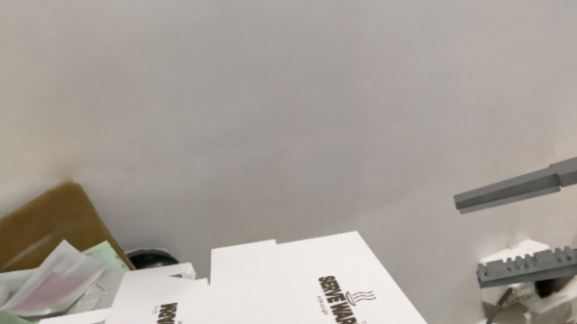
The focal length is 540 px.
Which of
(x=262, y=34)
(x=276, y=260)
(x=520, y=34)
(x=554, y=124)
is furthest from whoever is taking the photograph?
(x=554, y=124)

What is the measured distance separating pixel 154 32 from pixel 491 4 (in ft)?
1.761

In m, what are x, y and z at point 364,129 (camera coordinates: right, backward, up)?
(0.106, -0.763, 0.045)

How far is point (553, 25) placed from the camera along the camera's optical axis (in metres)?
0.934

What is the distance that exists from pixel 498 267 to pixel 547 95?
0.784 metres

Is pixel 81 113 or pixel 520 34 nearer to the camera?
pixel 81 113

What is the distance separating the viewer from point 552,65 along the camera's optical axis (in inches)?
37.29

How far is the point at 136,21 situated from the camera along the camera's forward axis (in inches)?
23.09

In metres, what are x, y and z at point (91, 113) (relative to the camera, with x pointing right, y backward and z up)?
(-0.211, -0.575, 0.052)

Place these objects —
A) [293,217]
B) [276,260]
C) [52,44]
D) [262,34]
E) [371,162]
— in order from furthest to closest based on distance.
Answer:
[371,162] > [293,217] > [262,34] > [52,44] > [276,260]

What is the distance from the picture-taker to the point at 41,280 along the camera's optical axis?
18.84 inches

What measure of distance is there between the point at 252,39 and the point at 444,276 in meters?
0.497

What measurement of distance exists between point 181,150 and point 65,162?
13.0cm

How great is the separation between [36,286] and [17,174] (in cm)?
13.1

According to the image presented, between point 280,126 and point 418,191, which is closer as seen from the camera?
point 280,126

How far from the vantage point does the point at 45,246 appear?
1.735 feet

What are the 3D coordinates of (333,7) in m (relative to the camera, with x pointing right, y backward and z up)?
(0.058, -0.711, 0.201)

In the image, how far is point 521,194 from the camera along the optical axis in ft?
0.827

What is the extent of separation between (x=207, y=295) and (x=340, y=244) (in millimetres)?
108

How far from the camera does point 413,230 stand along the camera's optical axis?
0.836m

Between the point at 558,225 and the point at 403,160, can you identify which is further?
the point at 558,225

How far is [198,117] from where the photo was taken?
0.637 m

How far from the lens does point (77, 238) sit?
21.22 inches
